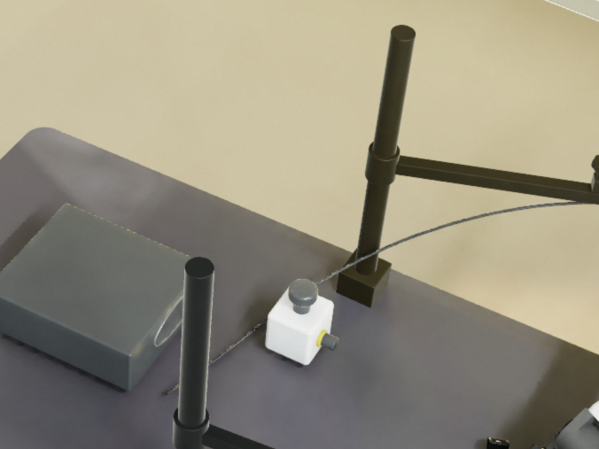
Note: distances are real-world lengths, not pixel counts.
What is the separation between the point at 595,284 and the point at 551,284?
0.10 meters

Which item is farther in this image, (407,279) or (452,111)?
(452,111)

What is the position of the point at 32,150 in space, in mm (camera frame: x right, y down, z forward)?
(-430, -118, 2671)

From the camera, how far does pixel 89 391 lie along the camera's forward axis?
7.619ft

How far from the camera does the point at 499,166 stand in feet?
12.40

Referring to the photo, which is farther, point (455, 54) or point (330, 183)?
point (455, 54)

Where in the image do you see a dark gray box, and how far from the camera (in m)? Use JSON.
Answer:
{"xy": [107, 332], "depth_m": 2.281}

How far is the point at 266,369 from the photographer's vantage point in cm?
237.6

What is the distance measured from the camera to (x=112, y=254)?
2.39m

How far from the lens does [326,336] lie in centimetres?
235.4

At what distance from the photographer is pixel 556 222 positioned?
3.67m

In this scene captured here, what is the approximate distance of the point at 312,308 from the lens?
7.722 feet

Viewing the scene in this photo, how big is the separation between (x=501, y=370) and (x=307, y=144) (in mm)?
1453

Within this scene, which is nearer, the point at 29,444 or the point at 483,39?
the point at 29,444

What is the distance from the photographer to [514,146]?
12.576 ft

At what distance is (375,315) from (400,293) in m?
0.06

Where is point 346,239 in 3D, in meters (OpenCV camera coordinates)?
(0.100, 0.033, 3.582)

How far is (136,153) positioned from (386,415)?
1528 millimetres
